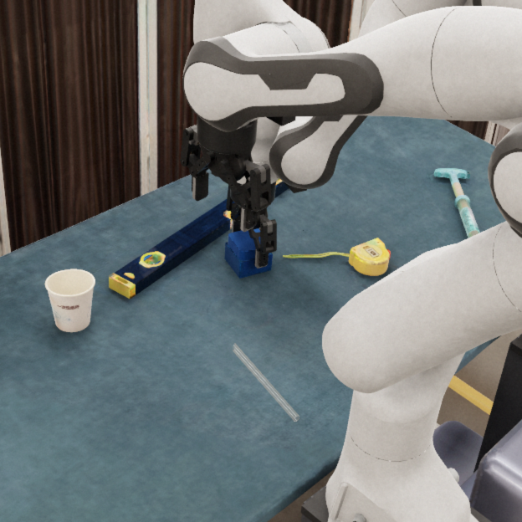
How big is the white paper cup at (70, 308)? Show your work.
Actual span: about 9.8 cm
Endpoints: (70, 269), (70, 332)
Span in pixels = 332 - 269 = 63 px
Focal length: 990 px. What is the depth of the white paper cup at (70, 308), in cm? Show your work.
Distance = focal length * actual span / span in pixels = 990 * 9.8 / 63 = 154.0 cm
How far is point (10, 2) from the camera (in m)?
1.841
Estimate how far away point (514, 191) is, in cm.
85.0
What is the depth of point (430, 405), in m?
1.195
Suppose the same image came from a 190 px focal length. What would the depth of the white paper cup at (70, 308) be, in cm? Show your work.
Distance = focal length * actual span / span in pixels = 190 * 9.8 / 63 = 29.6 cm
